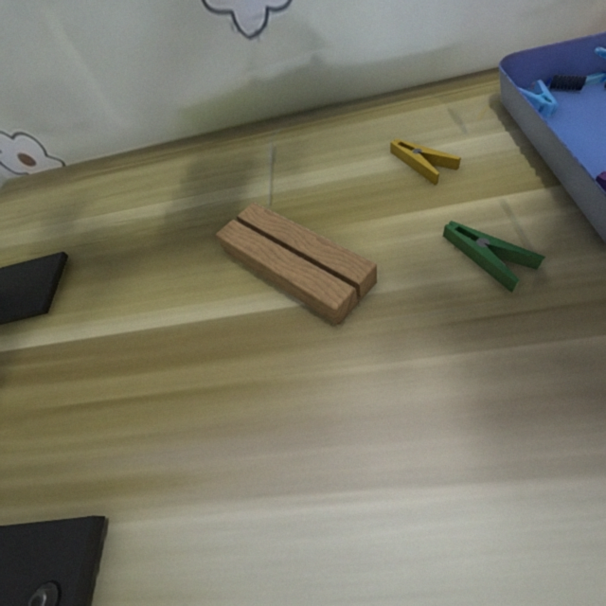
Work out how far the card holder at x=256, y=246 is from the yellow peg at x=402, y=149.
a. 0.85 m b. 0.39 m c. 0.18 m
c
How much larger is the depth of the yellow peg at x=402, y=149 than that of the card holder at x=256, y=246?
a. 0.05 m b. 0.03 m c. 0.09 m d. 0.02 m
a
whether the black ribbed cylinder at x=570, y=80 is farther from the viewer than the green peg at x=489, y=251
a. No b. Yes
b
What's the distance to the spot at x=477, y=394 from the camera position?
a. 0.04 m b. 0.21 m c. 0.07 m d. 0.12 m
b
